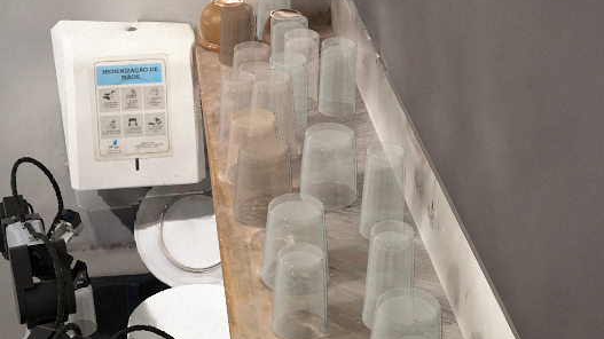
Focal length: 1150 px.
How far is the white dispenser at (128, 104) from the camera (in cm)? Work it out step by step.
Actual size ≈ 33.8 cm
Opposite edges: (122, 21), (134, 187)
Size in the image = √((134 - 122)² + (187 - 21)²) = 166 px
Distance = focal length × actual size / size in the image = 1150 × 33.8 / 166 = 234.2 cm
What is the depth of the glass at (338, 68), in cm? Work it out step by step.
Actual size ≈ 14.1 cm
Opposite edges: (336, 116), (340, 36)
Size in the image = √((340 - 336)² + (116 - 36)²) = 80 px
Distance = focal length × actual size / size in the image = 1150 × 14.1 / 80 = 202.7 cm
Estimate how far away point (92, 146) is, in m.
2.284
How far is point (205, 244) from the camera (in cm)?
249.2
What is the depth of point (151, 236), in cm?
248.4
